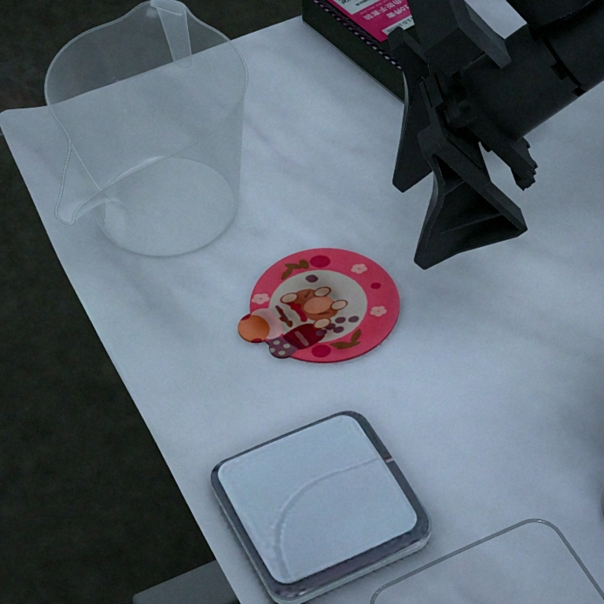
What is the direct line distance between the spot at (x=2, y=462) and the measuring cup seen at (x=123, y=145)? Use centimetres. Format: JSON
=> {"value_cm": 80.2}
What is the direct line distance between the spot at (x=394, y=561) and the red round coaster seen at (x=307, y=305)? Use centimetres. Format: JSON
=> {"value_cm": 22.6}
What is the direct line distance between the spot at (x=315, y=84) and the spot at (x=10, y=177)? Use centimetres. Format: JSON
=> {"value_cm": 104.1}
